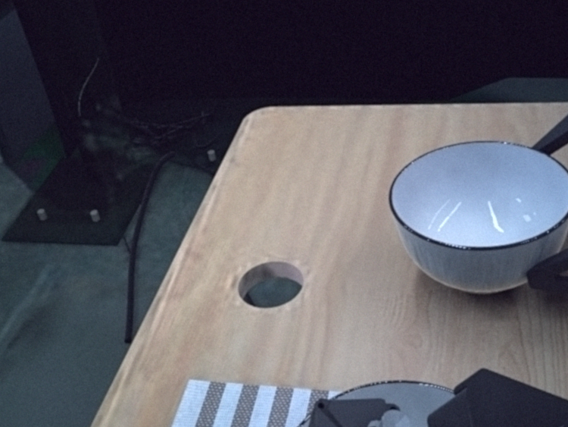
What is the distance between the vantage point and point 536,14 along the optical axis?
1.825m

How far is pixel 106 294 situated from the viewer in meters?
1.602

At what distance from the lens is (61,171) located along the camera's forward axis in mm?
1994

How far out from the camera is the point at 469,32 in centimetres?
183.3

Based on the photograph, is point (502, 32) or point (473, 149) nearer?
point (473, 149)

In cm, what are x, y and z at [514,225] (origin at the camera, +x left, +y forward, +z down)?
(-15.9, 53.9, 0.8)

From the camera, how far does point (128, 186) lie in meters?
1.890

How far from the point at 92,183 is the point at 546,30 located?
1.162 metres

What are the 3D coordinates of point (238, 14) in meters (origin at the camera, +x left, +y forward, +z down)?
(0.110, 1.879, -0.488)

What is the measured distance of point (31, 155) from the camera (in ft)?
6.877

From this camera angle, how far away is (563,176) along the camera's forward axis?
502mm

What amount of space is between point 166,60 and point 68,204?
1.593ft

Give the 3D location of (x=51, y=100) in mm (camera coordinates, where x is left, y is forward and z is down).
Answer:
(598, 1961, -290)

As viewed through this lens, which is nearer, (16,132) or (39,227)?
(39,227)

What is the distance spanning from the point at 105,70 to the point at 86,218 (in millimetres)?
348

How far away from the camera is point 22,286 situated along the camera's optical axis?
1666 mm

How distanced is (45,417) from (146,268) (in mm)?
392

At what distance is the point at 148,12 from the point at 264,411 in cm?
161.0

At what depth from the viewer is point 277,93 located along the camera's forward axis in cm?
211.0

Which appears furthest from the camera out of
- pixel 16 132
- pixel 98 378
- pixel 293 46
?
pixel 16 132

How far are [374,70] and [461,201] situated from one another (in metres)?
1.444

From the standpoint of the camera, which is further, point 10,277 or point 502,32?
point 502,32

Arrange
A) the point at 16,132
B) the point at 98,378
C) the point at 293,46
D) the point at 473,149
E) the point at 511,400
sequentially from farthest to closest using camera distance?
the point at 16,132 > the point at 293,46 > the point at 98,378 > the point at 473,149 > the point at 511,400
